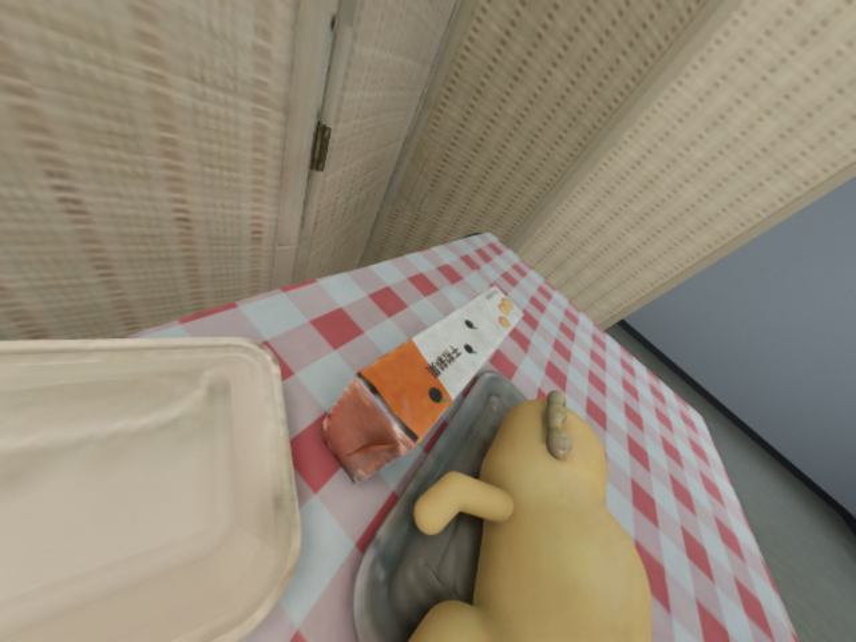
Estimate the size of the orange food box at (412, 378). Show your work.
Real size ≈ 20.6 cm
Opposite edges: (340, 465), (486, 290)
Apparent size = √((486 - 340)² + (465 - 290)²) = 228 px
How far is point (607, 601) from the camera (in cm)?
12.6
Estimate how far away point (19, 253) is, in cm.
21.2
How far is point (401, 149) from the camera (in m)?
0.66
